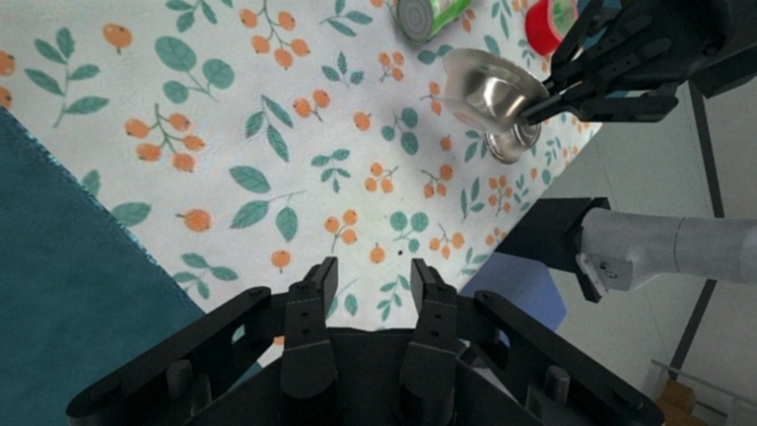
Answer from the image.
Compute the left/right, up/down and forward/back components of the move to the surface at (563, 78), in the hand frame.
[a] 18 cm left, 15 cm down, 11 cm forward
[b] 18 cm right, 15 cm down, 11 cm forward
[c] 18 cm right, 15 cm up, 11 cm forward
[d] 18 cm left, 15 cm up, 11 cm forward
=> c
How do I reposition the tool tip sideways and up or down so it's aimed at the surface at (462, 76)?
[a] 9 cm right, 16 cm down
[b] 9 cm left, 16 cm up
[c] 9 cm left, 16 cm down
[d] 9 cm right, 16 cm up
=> d
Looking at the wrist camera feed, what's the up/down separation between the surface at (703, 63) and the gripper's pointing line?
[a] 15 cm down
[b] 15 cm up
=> b
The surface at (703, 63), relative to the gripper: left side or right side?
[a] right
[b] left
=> a
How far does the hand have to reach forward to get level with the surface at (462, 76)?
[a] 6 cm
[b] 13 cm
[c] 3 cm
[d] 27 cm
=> b
